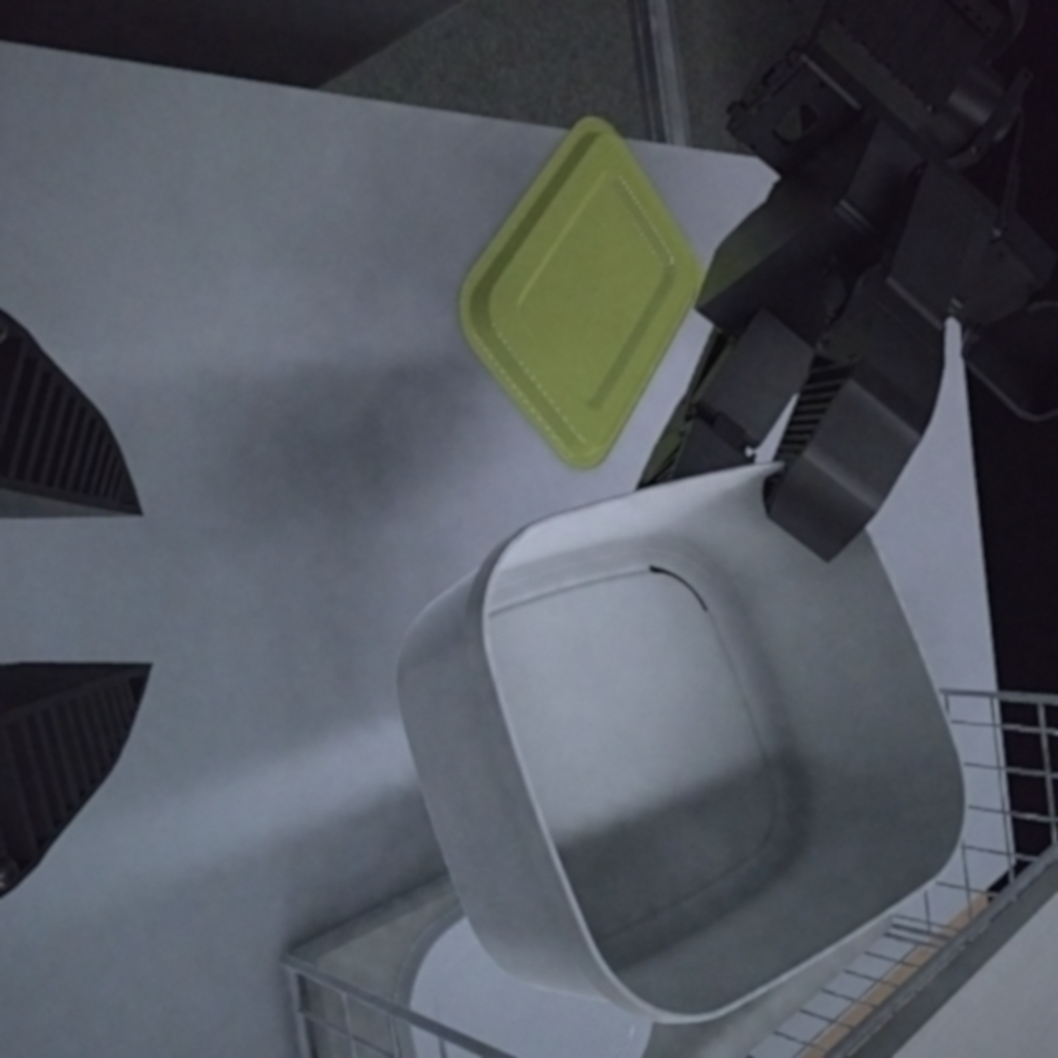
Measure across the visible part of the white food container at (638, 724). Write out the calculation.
True size ≈ 13.5 cm
Edge pixels: (438, 839), (925, 656)
Apparent size = sqrt((925 - 438)^2 + (839 - 656)^2) = 520 px
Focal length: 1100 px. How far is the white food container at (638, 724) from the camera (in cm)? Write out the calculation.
Depth = focal length * true size / apparent size = 1100 * 13.5 / 520 = 28.6 cm
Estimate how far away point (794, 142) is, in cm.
39.1
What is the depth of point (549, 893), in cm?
22.2
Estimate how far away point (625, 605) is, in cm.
32.0
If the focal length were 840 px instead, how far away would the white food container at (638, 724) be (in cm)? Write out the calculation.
Depth = focal length * true size / apparent size = 840 * 13.5 / 520 = 21.8 cm
